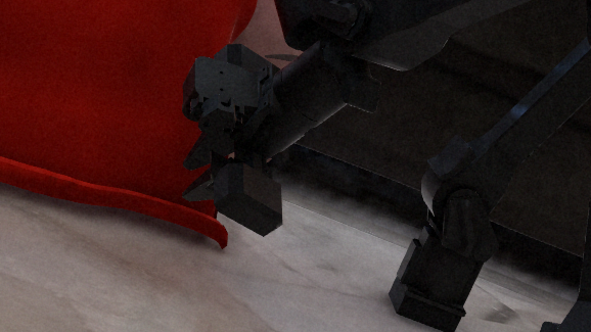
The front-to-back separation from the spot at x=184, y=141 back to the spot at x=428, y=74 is 0.34 metres.
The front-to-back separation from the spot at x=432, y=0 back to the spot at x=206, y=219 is 0.25 metres.
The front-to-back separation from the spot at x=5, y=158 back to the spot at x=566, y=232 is 0.50 metres.
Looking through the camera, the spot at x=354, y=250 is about 1.54 metres away.
